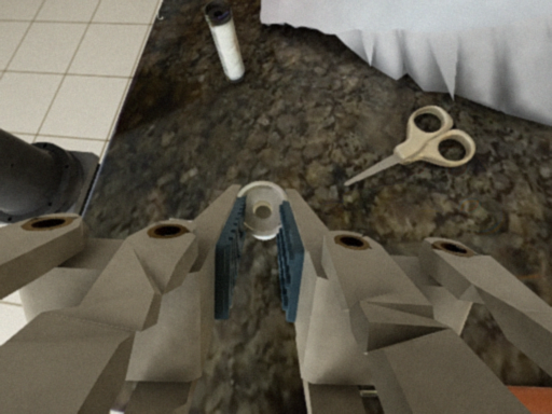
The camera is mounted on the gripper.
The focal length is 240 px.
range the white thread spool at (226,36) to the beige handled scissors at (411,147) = 16.6 centimetres
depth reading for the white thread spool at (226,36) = 18.3 centimetres
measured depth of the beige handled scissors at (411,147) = 18.6 centimetres
